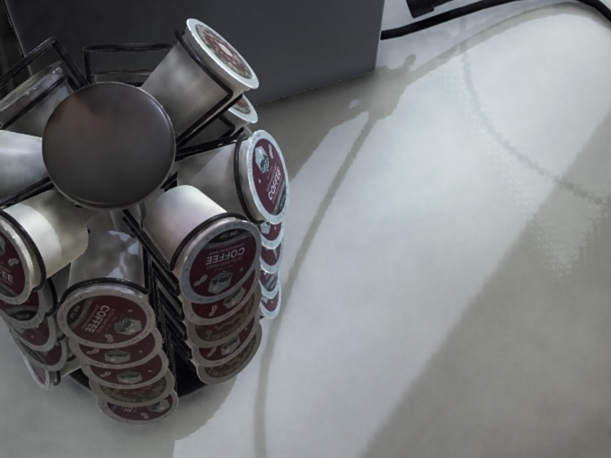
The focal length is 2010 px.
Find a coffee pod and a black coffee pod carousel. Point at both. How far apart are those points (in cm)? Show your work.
Coffee pod: at (119, 324), depth ≈ 103.3 cm
Black coffee pod carousel: at (129, 154), depth ≈ 100.1 cm
Gap across the image ≈ 8.7 cm
Depth gap = 103.3 − 100.1 = 3.2 cm
Distance = √(gap across the image² + depth gap²) = √(8.7² + 3.2²) = 9.3 cm
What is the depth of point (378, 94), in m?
1.375
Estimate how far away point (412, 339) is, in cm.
132.8
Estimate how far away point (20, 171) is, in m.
1.042
